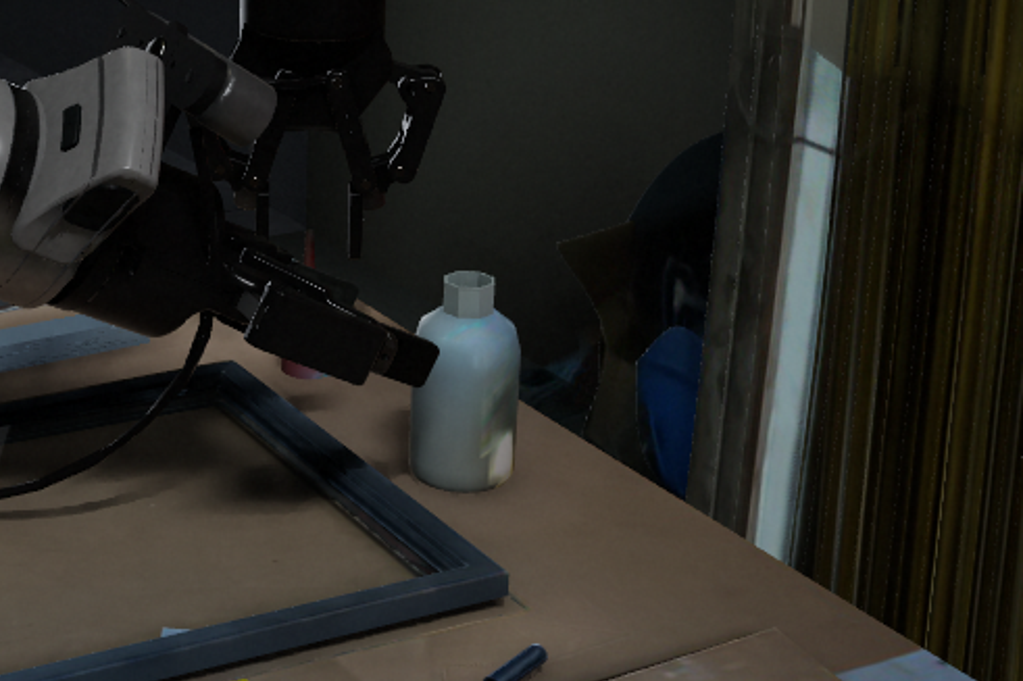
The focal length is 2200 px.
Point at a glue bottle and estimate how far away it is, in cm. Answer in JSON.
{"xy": [484, 365], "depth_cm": 103.9}
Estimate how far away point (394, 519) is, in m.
1.012
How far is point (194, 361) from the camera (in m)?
0.970
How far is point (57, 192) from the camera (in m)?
0.880
